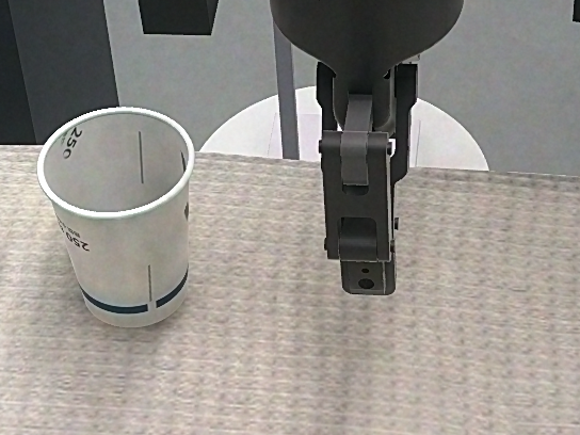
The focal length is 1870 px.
[request] Guess how far the white paper cup at x=121, y=272 is from the lens.
[reply] about 34.8 inches
[request] Tell me how far it is between the spot at x=81, y=194 and the white paper cup at x=121, y=272.
[reply] about 2.1 inches
[request] Work out whether the spot at x=407, y=12 or the spot at x=81, y=194 is the more distant one.
[reply] the spot at x=81, y=194
[request] Kindly provide the distance between the spot at x=303, y=39 and the spot at x=407, y=12.
[reply] about 1.7 inches
